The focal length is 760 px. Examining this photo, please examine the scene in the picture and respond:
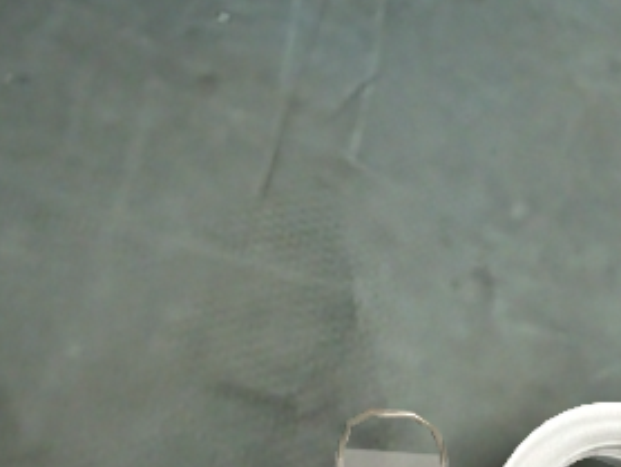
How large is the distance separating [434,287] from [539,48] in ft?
0.234

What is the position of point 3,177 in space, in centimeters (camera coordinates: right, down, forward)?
(-6.4, -1.2, 16.8)

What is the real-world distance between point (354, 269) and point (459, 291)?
0.024m

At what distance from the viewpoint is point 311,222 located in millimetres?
171

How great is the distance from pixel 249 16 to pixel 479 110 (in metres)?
0.060

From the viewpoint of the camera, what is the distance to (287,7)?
0.617 ft

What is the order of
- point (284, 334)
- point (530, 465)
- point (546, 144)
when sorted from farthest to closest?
1. point (546, 144)
2. point (284, 334)
3. point (530, 465)

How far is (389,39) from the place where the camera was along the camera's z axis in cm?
18.8

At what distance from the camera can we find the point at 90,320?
16.0cm

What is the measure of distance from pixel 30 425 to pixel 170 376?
1.08 inches

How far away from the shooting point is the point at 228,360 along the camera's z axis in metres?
0.160

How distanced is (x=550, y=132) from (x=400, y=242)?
0.049 metres

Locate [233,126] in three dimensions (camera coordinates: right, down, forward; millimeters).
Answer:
(-17, -24, 177)

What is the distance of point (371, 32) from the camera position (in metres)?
0.188

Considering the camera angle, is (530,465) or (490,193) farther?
(490,193)

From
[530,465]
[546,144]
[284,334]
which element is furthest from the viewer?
[546,144]

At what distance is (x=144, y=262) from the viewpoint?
165mm

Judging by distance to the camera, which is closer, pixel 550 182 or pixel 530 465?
pixel 530 465

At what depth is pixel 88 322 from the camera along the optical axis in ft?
0.524

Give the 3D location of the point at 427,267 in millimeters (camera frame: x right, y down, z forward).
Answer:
(27, 8, 171)

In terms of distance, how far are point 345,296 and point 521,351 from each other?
4.2 centimetres

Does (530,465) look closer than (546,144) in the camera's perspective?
Yes

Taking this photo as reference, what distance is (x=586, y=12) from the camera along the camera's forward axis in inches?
7.78
